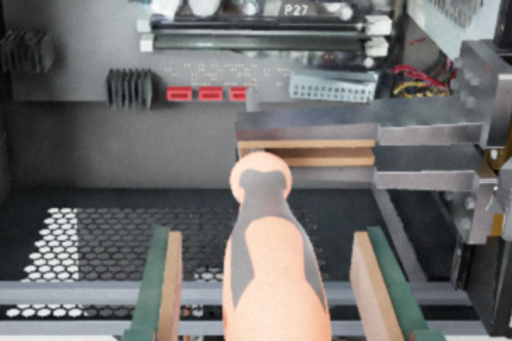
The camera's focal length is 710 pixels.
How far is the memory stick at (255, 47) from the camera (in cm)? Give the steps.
Physical span ≈ 12.2 cm
Edges: (155, 46), (362, 49)
Span in pixels = √((362 - 155)² + (49 - 46)²) = 207 px
Distance = focal length × physical span / span in pixels = 710 × 12.2 / 207 = 41.8 cm
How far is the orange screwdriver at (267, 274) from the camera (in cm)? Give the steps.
Physical span ≈ 2.3 cm
Edges: (223, 274), (320, 274)
Span in pixels = 320 - 223 = 97 px
Distance = focal length × physical span / span in pixels = 710 × 2.3 / 97 = 16.8 cm
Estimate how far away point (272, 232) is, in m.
0.174
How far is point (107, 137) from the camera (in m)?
0.488
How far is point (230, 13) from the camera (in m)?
0.433
